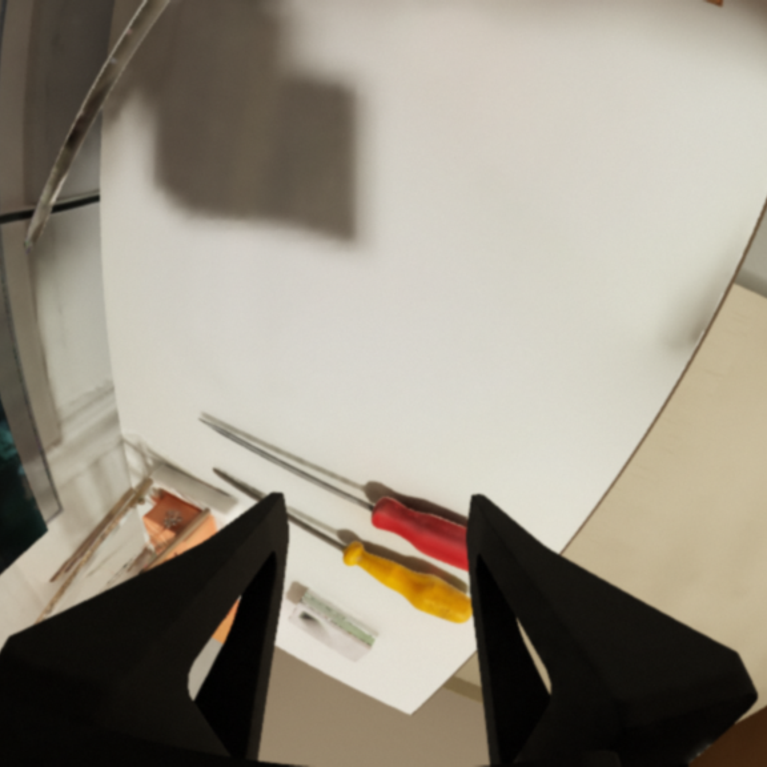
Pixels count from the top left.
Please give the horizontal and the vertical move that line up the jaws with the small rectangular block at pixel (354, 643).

0.023 m to the left; 0.269 m down

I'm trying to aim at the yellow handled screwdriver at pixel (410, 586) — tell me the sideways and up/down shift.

0.018 m to the right; 0.162 m down

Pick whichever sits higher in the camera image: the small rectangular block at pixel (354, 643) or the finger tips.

the finger tips

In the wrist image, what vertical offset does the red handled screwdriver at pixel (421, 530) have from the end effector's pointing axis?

0.108 m down

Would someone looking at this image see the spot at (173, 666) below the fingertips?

yes

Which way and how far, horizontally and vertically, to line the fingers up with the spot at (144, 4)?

0.051 m to the left; 0.121 m up

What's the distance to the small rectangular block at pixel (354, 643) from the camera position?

0.357 m

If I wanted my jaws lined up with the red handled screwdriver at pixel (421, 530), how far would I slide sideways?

0.021 m to the right

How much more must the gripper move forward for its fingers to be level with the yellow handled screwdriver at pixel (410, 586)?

0.114 m

